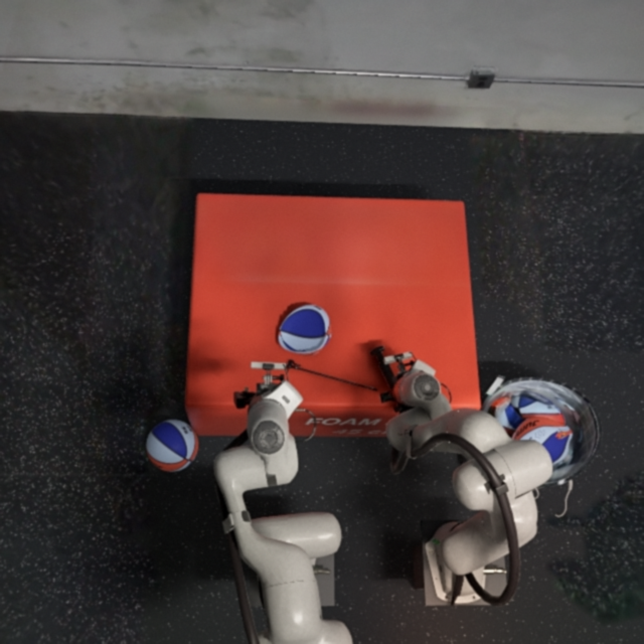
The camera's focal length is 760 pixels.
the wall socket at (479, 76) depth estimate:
290 cm.
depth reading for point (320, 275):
251 cm.
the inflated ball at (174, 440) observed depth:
254 cm.
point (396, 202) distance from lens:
262 cm.
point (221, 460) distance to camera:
165 cm.
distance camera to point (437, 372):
242 cm.
